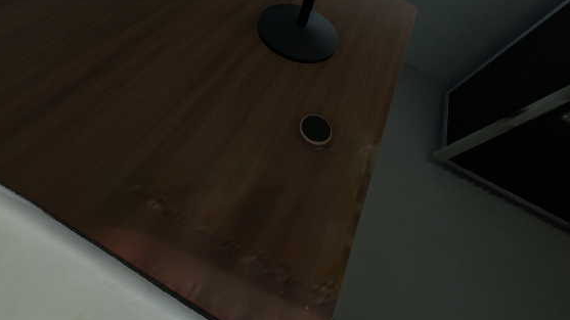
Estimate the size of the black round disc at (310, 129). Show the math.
Real size ≈ 4.5 cm
Endpoints: (299, 129), (331, 129)
Apparent size = 331 − 299 = 32 px
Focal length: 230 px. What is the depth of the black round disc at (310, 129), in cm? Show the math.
Distance = focal length × real size / apparent size = 230 × 4.5 / 32 = 32.3 cm
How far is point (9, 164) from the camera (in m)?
0.218
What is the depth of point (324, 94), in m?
0.353
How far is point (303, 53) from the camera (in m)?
0.375
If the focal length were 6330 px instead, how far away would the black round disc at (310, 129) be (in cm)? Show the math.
Distance = focal length × real size / apparent size = 6330 × 4.5 / 32 = 890.2 cm
